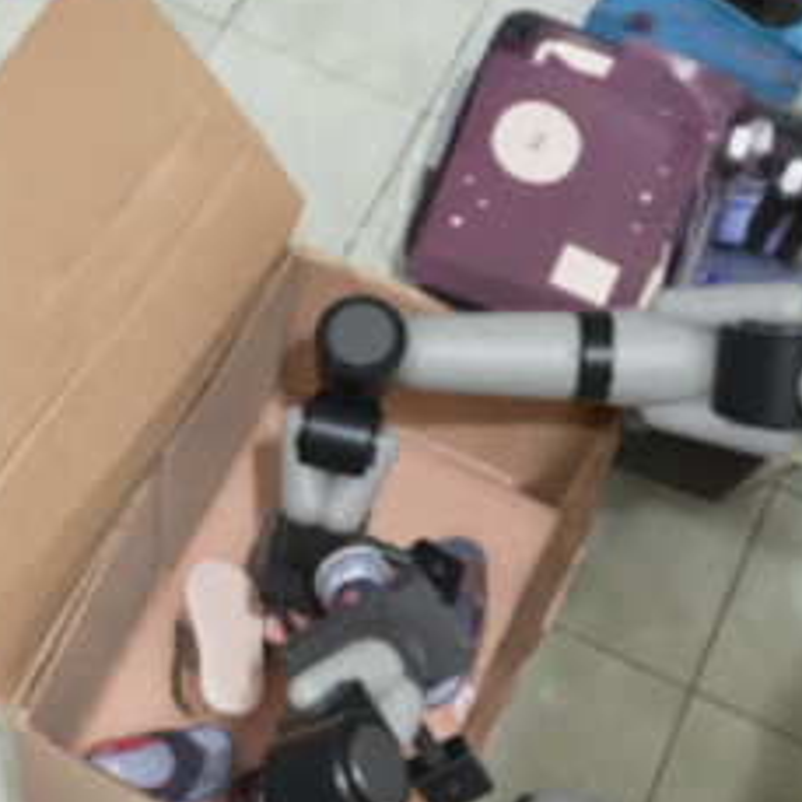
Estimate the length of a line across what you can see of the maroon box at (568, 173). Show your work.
Actual size ≈ 29.0 cm
Edges: (462, 132), (689, 221)
Size in pixels = sqrt((689 - 462)^2 + (221 - 132)^2) = 244 px
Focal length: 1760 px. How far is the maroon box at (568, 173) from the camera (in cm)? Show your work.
Depth = focal length * actual size / size in pixels = 1760 * 29.0 / 244 = 209.2 cm
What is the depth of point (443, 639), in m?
1.082
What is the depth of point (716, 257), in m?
2.086
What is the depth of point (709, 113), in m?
2.083
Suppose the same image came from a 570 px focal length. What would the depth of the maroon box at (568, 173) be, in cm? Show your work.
Depth = focal length * actual size / size in pixels = 570 * 29.0 / 244 = 67.7 cm
